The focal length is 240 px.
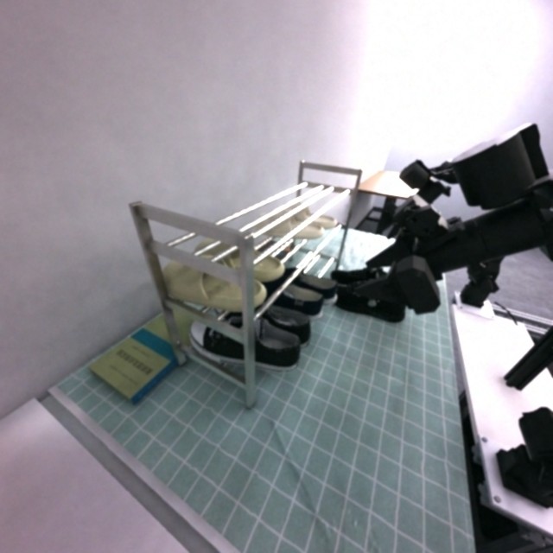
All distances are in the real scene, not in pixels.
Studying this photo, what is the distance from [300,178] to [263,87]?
0.333 meters

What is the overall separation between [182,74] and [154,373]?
2.341 feet

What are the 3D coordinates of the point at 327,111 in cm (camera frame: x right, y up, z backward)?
(29.1, 93.8, -134.4)

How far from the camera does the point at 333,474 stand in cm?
42.6

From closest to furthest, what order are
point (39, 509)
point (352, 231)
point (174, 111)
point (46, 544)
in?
point (46, 544) < point (39, 509) < point (174, 111) < point (352, 231)

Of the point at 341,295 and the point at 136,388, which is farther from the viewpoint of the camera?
the point at 341,295

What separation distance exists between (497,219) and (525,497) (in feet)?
1.669

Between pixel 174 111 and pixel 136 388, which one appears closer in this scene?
pixel 136 388

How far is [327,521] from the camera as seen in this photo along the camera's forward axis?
0.375m

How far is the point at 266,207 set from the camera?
1.099 m

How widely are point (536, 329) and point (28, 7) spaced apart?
143.7cm

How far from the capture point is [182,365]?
59.4cm

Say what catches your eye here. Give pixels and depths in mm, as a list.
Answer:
- metal shoe rack (219,270): 346 mm

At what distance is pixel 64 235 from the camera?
47.0 centimetres

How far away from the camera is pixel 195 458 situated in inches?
17.20

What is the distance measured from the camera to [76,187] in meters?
0.463

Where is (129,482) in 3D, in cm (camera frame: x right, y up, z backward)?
(-25.7, -35.9, -41.3)

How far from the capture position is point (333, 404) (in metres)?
0.533
